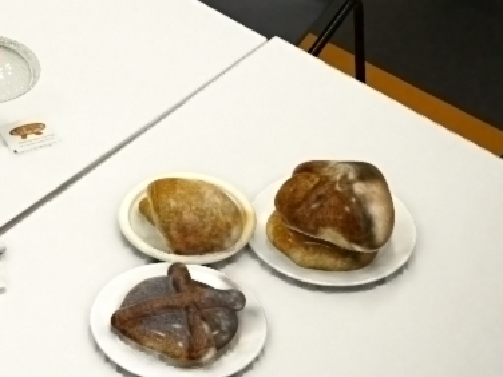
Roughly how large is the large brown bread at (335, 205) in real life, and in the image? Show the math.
True size ~ 12.7 cm
Endpoints: (274, 205), (392, 205)
Size in the image = 392 - 274 = 118 px
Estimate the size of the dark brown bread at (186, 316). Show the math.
True size ~ 12.4 cm
Endpoints: (131, 289), (232, 339)
Size in the image = sqrt((232 - 131)**2 + (339 - 289)**2) = 113 px
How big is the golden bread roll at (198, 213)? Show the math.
True size ~ 9.2 cm
Endpoints: (154, 220), (238, 207)
Size in the image = sqrt((238 - 154)**2 + (220 - 207)**2) = 85 px
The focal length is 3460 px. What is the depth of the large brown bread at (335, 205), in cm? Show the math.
Distance from the camera = focal length * true size / size in the image = 3460 * 12.7 / 118 = 372.4 cm
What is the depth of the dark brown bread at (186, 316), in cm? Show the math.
Distance from the camera = focal length * true size / size in the image = 3460 * 12.4 / 113 = 379.7 cm
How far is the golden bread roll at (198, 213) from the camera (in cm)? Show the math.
Distance from the camera = focal length * true size / size in the image = 3460 * 9.2 / 85 = 374.5 cm
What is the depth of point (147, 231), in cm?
378.6
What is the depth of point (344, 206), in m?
3.693
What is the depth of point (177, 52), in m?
4.041
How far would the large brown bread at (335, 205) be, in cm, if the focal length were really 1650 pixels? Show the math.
Distance from the camera = focal length * true size / size in the image = 1650 * 12.7 / 118 = 177.6 cm
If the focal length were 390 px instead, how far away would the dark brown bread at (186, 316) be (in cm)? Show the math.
Distance from the camera = focal length * true size / size in the image = 390 * 12.4 / 113 = 42.8 cm
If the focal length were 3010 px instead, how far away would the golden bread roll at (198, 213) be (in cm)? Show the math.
Distance from the camera = focal length * true size / size in the image = 3010 * 9.2 / 85 = 325.8 cm
